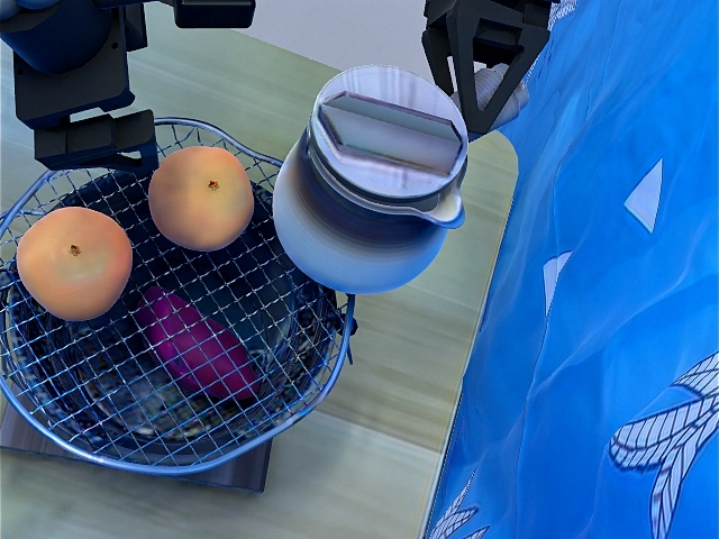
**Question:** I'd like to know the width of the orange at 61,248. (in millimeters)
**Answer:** Roughly 73mm

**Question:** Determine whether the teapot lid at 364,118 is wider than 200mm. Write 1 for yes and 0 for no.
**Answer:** 0

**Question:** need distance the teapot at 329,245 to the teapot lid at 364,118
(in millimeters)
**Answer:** Roughly 81mm

